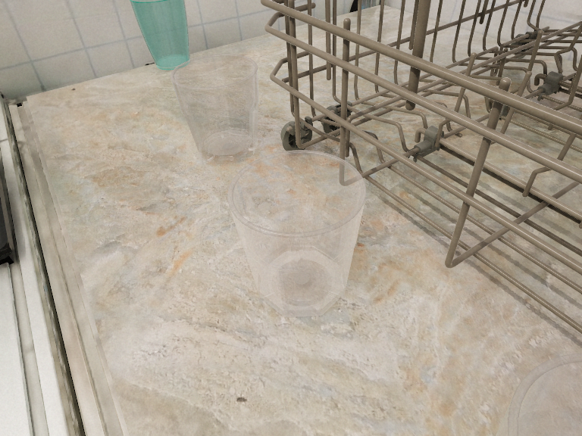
The range from the camera to the grey wire dish rack at 301,136 is 40.7 cm.
The range from the camera to point 550,122 is 16.1 cm.
The range from the camera to the clear cup at 281,242 is 21.9 cm.
The range from the camera to point 543,237 is 32.6 cm.
The range from the camera to point 364,253 is 32.3 cm.
